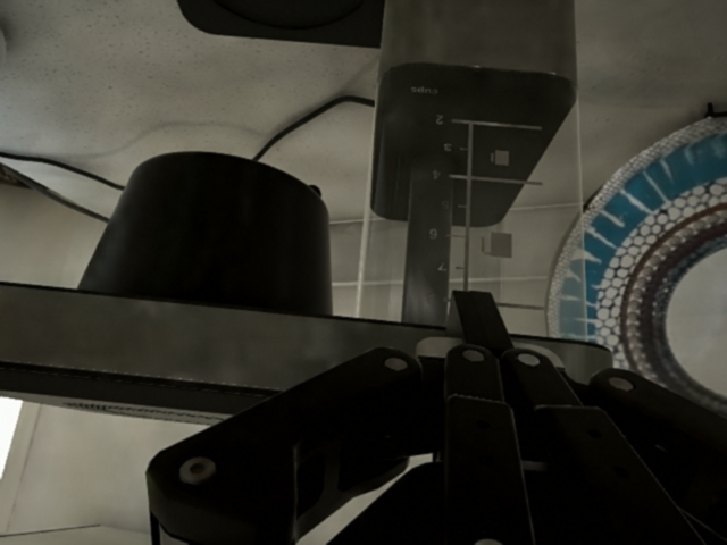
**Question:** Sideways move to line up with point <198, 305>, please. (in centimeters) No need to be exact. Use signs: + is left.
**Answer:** 9

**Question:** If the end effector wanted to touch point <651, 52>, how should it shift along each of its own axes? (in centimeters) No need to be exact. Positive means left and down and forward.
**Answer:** (-20, -7, 37)

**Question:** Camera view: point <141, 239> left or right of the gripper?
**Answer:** left

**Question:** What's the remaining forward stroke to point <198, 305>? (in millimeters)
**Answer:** 23

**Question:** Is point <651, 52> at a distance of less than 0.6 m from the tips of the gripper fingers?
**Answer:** Yes.

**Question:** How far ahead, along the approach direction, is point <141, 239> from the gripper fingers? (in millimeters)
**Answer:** 68

